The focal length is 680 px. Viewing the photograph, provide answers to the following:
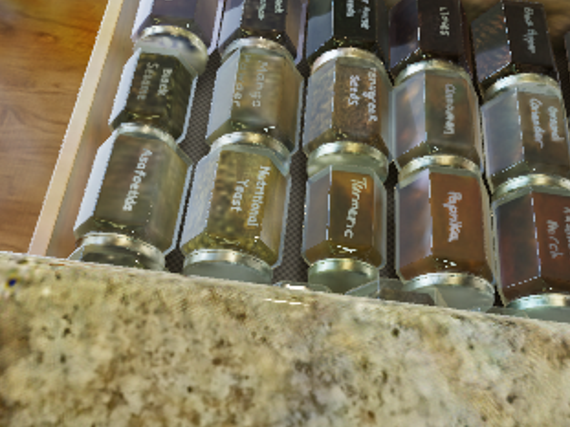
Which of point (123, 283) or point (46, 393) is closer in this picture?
point (46, 393)

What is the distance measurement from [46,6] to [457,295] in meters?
1.473

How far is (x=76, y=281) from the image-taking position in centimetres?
37.2

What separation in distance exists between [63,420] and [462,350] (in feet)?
0.682

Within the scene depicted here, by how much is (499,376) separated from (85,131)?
330 millimetres

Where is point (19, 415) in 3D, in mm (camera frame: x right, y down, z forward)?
(-129, 97, 338)

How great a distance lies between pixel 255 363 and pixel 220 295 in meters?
0.041

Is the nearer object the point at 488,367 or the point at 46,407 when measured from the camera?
the point at 46,407

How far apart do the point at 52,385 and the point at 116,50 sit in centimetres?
31.5

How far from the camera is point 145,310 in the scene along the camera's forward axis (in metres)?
0.368

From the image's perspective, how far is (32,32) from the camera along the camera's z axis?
1.611 meters

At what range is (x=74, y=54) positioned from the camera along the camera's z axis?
1.592 m

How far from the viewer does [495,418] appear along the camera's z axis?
0.359 meters

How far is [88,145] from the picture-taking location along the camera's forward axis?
1.713ft

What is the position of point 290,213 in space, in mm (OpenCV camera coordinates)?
(4, 0, 570)

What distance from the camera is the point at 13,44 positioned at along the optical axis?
1588 mm

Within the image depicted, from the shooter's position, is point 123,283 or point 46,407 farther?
point 123,283

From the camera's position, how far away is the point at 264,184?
19.93 inches

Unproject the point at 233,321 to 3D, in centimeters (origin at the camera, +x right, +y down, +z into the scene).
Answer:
(-2.8, 5.7, 37.0)

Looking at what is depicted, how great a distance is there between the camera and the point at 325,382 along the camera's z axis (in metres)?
0.360

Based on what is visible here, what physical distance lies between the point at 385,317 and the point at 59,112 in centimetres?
129.6
